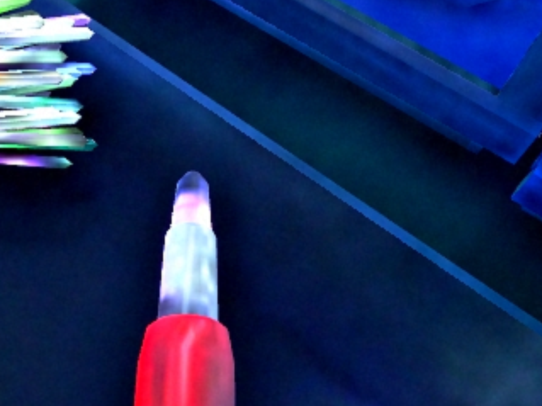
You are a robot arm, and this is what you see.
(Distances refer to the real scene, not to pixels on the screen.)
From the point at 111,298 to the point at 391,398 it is 0.05 m.
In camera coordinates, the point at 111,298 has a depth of 0.11 m.
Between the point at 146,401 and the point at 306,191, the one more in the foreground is the point at 146,401.
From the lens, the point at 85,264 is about 0.12 m away.
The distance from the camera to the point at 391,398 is 0.11 m.
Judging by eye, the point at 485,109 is 0.12 m from the camera.
